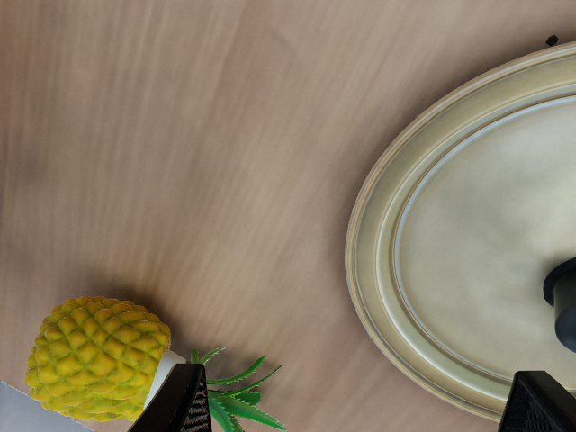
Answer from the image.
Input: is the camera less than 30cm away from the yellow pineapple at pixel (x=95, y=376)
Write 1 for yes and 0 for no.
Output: 1
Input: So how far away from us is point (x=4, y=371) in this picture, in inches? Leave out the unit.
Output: 13.6
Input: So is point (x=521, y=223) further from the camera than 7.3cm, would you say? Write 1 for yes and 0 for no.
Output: 1
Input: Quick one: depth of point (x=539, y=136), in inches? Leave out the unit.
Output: 6.1
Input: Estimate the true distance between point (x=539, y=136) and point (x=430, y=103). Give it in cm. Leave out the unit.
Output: 3.6
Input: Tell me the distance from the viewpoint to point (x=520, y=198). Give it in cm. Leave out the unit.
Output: 16.3
